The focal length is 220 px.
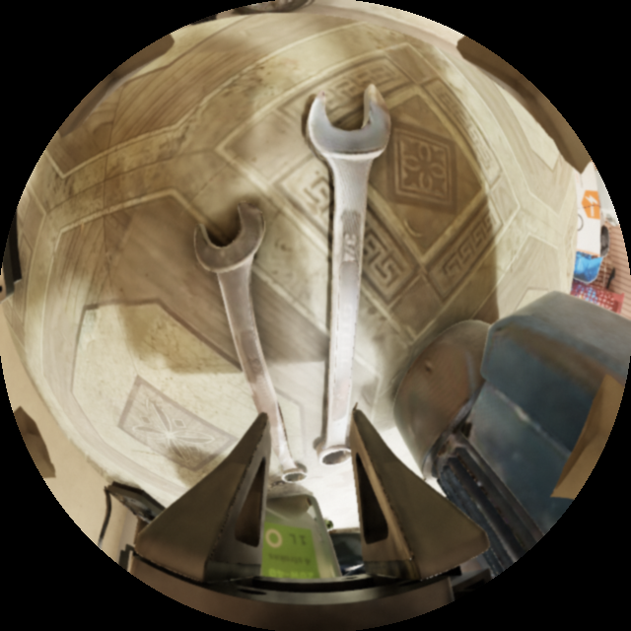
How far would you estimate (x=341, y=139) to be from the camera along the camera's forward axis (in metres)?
0.073

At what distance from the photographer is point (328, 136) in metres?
0.071

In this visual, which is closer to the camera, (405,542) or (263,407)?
(405,542)

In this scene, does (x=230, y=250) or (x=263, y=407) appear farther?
(x=263, y=407)

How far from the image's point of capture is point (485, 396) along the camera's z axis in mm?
70

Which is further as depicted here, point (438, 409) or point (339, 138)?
point (438, 409)

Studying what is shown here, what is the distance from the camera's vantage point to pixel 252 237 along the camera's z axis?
0.085 m

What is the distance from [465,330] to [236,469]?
14.1cm

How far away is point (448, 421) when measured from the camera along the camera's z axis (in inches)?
3.39

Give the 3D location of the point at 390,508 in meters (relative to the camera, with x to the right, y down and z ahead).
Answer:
(0.019, 0.048, 0.037)

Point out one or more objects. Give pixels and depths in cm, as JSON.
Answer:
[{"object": "silver combination wrench", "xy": [349, 185], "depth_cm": 8.3}]

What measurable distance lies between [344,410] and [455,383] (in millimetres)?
68

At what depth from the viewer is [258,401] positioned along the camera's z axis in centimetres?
11.7

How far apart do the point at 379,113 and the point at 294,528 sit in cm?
31.2

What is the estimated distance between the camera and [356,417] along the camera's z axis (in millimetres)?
83

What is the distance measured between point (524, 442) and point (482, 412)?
2.6 centimetres

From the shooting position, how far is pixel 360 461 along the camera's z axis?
3.03 inches

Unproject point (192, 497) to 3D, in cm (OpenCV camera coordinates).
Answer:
(-3.2, 4.8, 3.7)
